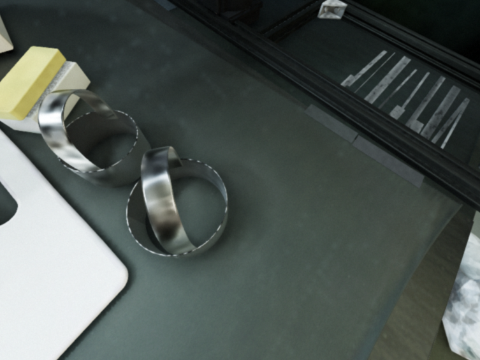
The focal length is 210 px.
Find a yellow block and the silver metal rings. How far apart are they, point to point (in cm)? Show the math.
Yellow block: at (14, 94), depth ≈ 15.9 cm
Silver metal rings: at (159, 199), depth ≈ 9.2 cm
Gap in the image plane ≈ 15.4 cm
Depth gap = 15.9 - 9.2 = 6.7 cm
Straight-line distance = √(gap in the image plane² + depth gap²) = √(15.4² + 6.7²) = 16.8 cm
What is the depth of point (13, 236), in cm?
14.0
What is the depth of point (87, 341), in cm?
12.5
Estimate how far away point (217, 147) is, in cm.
19.5
